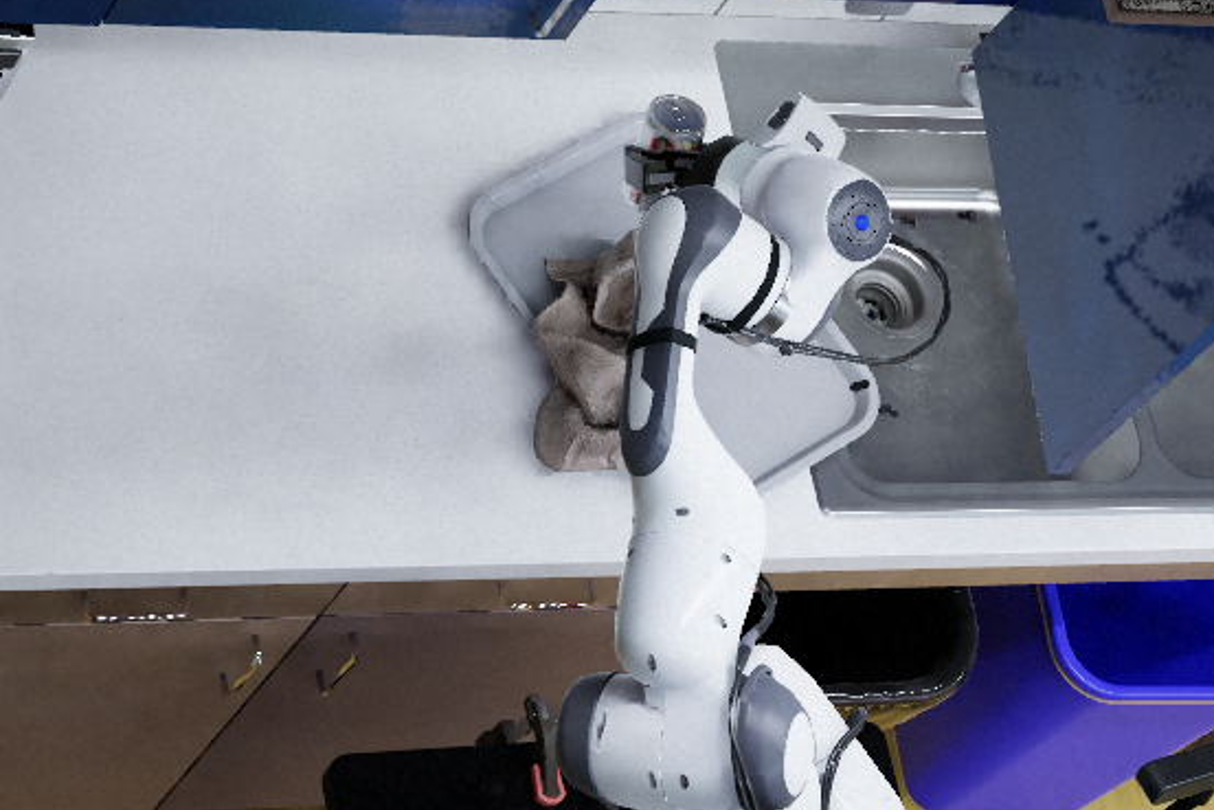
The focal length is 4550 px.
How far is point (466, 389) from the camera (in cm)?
451.8
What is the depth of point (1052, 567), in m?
4.863
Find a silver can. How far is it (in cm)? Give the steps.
Pixel: (666, 124)
Edges: (643, 116), (704, 134)
Span in the image = √((704 − 643)² + (134 − 116)²) = 64 px
Physical span ≈ 5.7 cm
Distance from the camera = focal length × physical span / span in the image = 4550 × 5.7 / 64 = 405.2 cm
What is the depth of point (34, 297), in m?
4.369
